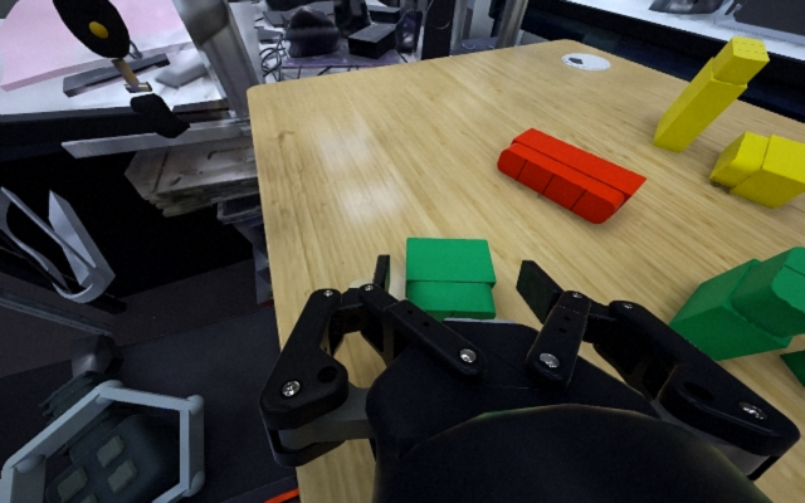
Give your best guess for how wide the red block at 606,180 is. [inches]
My estimate is 2.7 in.
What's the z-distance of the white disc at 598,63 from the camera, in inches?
Maybe 19.5 in.
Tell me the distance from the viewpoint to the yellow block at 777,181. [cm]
It's 24.0 cm away.
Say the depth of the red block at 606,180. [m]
I'd estimate 0.230 m.
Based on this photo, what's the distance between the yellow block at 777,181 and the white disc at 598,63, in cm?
It comes to 40.9 cm.
